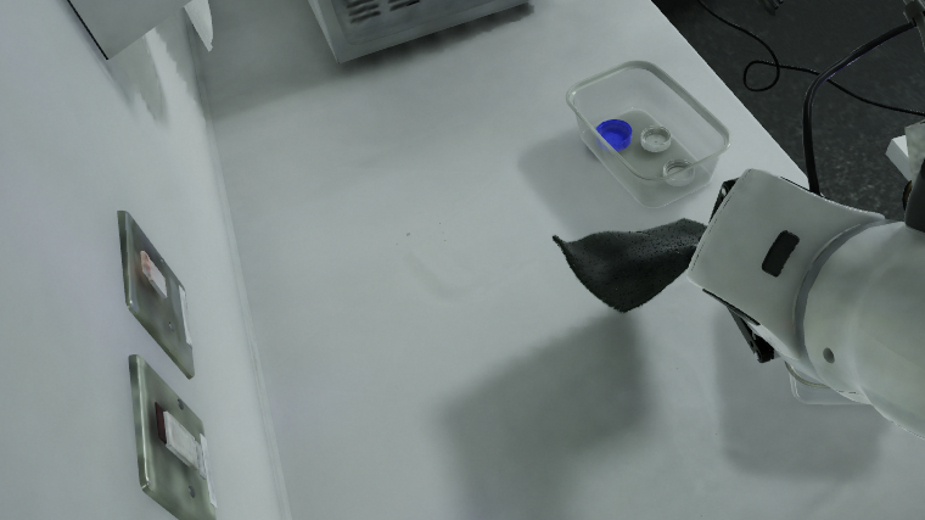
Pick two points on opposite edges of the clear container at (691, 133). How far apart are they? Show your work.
Physical size ~ 11.4 cm
Edges: (607, 167), (685, 90)
Apparent size = sqrt((685 - 607)**2 + (167 - 90)**2) = 110 px
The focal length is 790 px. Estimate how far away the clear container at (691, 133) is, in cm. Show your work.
Distance = focal length * physical size / apparent size = 790 * 11.4 / 110 = 81.9 cm
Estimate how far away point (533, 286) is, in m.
0.757
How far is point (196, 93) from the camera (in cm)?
96.2
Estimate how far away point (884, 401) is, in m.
0.321
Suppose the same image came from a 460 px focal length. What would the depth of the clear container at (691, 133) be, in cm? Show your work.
Distance = focal length * physical size / apparent size = 460 * 11.4 / 110 = 47.7 cm
